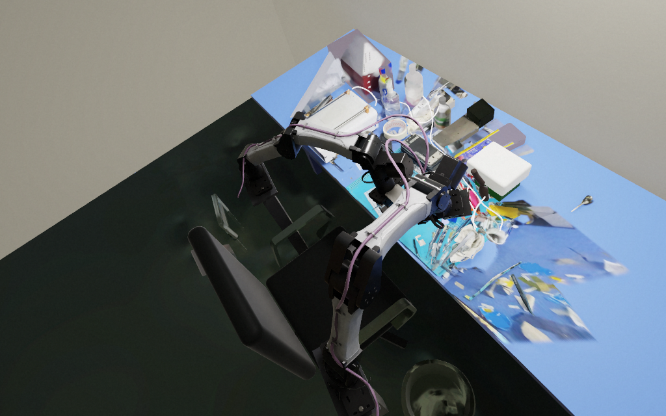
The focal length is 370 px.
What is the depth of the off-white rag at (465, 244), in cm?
111.0
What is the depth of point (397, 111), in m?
1.432
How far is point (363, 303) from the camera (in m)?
0.681
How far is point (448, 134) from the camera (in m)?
1.324
